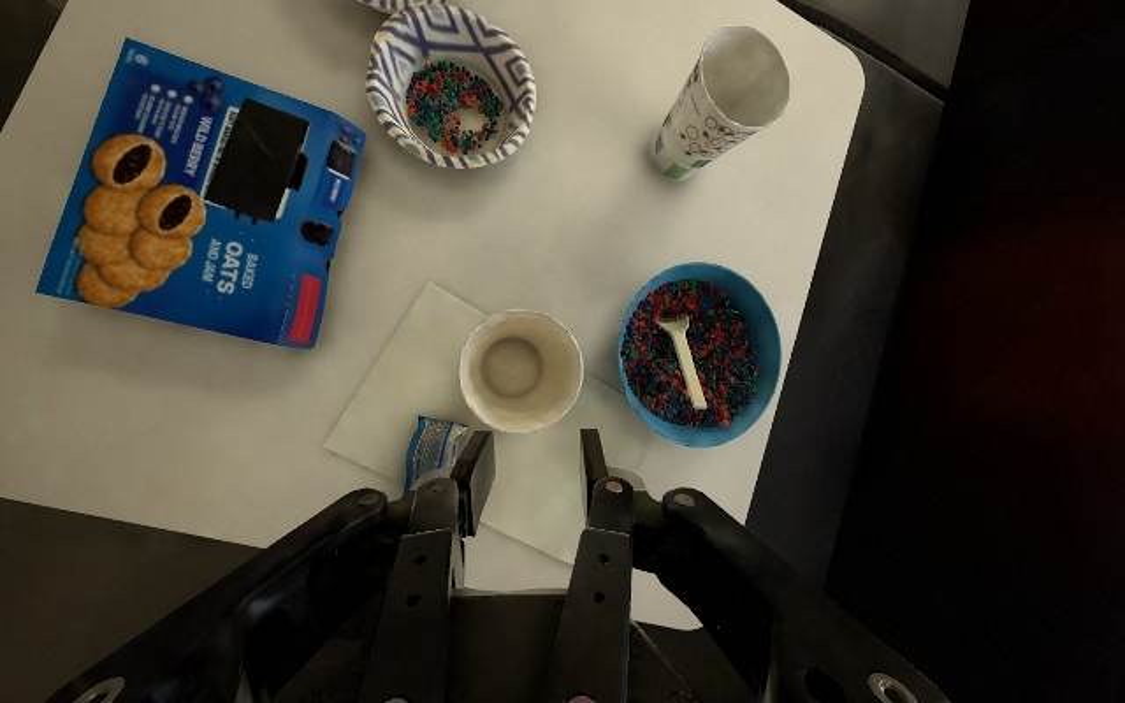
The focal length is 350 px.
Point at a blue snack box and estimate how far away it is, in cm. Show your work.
Location: (229, 232)
Opposite edges: (174, 322), (253, 84)
Span in the image = sqrt((253 - 174)^2 + (322 - 84)^2) = 251 px
Physical span: about 19.5 cm
Depth = focal length * physical span / span in the image = 350 * 19.5 / 251 = 27.2 cm
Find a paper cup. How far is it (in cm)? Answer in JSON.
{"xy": [512, 357], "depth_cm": 34.6}
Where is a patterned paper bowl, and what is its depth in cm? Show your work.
Location: (424, 28)
Opposite edges: (367, 70), (535, 104)
Span in the image = sqrt((535 - 367)^2 + (104 - 70)^2) = 171 px
Physical span: about 14.7 cm
Depth = focal length * physical span / span in the image = 350 * 14.7 / 171 = 30.1 cm
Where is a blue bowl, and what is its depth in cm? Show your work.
Location: (719, 276)
Opposite edges: (659, 434), (739, 274)
Span in the image = sqrt((739 - 659)^2 + (434 - 274)^2) = 179 px
Physical span: about 17.6 cm
Depth = focal length * physical span / span in the image = 350 * 17.6 / 179 = 34.4 cm
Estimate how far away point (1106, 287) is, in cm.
53.9
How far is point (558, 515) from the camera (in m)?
0.360
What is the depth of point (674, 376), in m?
0.367
